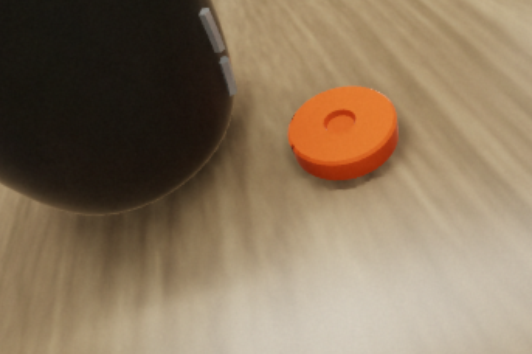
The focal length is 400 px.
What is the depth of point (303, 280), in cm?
10.9
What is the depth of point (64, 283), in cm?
13.4
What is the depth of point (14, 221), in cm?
16.5
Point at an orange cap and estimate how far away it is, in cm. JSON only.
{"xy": [323, 128], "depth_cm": 13.1}
